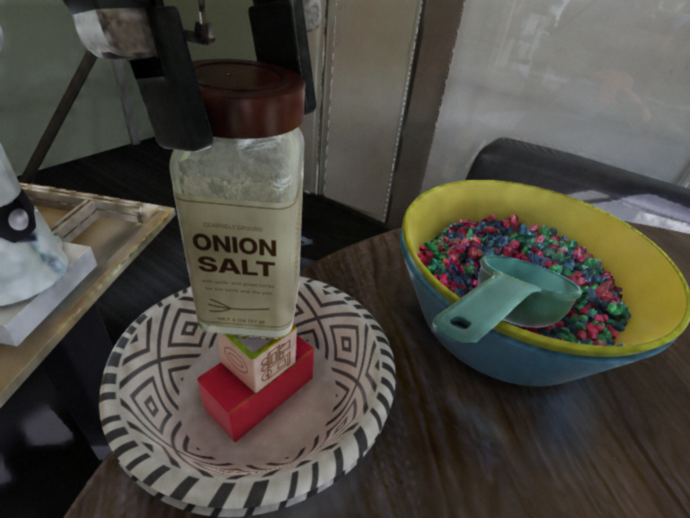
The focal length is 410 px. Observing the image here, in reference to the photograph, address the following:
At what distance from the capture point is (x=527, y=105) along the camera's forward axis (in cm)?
157.9

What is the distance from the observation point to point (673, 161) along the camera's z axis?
1.398 meters

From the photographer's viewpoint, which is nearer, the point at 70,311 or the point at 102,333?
the point at 70,311

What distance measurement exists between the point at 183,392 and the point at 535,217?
0.290 metres

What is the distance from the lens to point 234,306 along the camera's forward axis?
17.1cm

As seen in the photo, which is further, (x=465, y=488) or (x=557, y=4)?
(x=557, y=4)

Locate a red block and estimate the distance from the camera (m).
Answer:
[236,412], 0.203 m

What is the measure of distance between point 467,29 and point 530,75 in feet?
1.002

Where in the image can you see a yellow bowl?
[669,291]

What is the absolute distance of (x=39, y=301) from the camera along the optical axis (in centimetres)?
62.3

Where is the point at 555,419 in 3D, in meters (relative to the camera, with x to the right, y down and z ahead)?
(0.130, 0.099, 0.250)

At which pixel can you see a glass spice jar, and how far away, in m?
[243,239], 0.149 m

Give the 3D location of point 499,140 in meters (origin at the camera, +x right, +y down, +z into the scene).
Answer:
(0.564, -0.430, 1.477)

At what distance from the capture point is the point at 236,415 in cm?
20.4

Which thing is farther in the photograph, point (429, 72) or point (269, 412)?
point (429, 72)

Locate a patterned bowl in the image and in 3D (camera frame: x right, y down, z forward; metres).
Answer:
[343, 386], at (-0.001, 0.076, 0.243)

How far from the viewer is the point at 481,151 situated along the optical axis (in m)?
1.453

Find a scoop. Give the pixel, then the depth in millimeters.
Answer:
(529, 289), 227 millimeters

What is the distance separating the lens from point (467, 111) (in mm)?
1721

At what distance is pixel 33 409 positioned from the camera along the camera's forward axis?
1.071 metres

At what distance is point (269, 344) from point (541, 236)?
241 millimetres

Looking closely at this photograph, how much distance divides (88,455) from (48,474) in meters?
0.084
